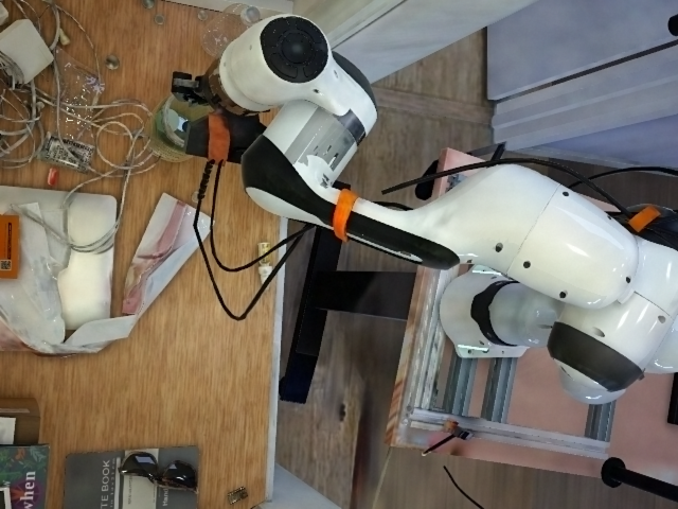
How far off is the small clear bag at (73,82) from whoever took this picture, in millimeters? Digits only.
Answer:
1176
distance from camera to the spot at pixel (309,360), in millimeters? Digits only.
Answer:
1991
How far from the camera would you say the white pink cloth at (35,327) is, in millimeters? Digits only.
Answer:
1134
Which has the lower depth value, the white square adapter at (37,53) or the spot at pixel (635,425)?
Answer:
white square adapter at (37,53)
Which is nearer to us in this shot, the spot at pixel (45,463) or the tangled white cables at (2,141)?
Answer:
spot at pixel (45,463)
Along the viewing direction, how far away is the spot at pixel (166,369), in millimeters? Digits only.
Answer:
1241
